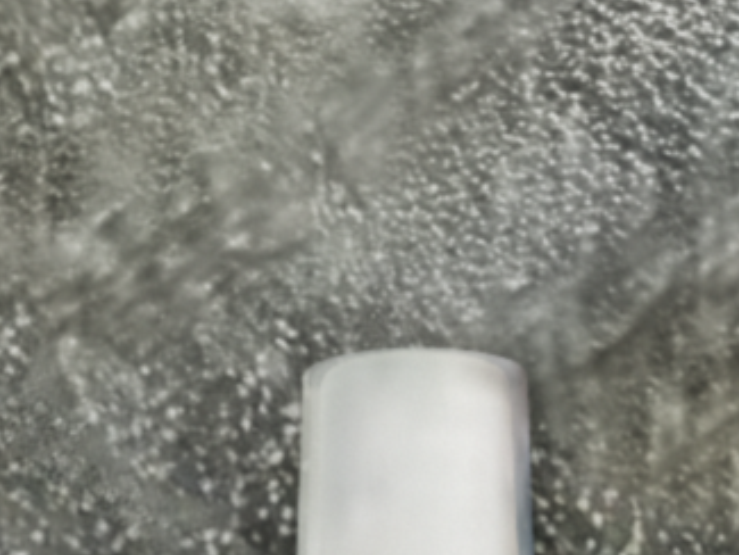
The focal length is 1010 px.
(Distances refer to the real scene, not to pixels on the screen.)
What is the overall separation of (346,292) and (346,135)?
3.8cm

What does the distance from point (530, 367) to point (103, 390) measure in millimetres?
86

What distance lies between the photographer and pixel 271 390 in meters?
0.20

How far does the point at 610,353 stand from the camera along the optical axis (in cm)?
20.2

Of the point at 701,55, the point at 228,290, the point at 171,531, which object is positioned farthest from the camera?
the point at 701,55

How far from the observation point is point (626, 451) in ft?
0.64

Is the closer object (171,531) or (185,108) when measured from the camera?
(171,531)

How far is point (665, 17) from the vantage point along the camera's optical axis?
237 mm

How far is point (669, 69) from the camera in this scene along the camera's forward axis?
0.23 m

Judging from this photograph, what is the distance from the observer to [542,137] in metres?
0.22

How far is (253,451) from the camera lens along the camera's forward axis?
19.6cm

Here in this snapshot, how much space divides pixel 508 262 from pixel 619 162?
0.04m

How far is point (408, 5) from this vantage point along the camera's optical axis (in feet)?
0.79

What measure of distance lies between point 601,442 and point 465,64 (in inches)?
3.63

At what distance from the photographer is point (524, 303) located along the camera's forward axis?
0.681 ft

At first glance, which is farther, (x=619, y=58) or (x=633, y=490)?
(x=619, y=58)

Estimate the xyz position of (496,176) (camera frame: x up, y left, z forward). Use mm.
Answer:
(22, -28, 221)

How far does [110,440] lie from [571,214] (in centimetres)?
10.6

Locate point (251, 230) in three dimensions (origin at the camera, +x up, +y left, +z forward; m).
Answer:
(0.010, 0.025, 0.217)

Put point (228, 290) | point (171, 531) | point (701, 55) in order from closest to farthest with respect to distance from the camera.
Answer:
point (171, 531)
point (228, 290)
point (701, 55)

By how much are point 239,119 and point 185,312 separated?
48mm

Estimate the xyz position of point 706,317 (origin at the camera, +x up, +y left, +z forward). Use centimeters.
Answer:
(-0.8, -6.9, 20.5)

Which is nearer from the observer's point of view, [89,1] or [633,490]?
[633,490]
